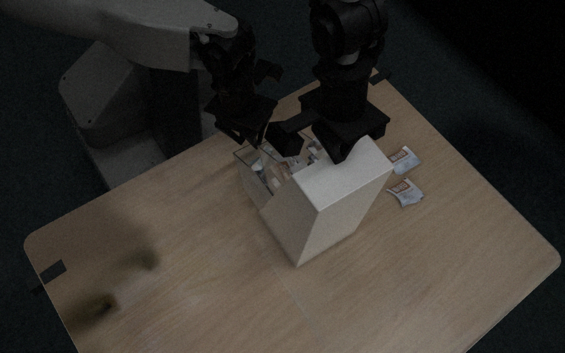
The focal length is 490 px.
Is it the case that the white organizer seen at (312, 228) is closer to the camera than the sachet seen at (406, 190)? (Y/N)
Y
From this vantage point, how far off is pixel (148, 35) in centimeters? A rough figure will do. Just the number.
64
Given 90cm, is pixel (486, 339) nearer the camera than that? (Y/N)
N
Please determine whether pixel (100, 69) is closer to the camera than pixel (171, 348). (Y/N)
N
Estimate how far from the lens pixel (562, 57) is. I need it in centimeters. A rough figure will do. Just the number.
168
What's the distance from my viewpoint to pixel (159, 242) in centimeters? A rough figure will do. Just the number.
86
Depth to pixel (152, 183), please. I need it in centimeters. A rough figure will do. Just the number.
92
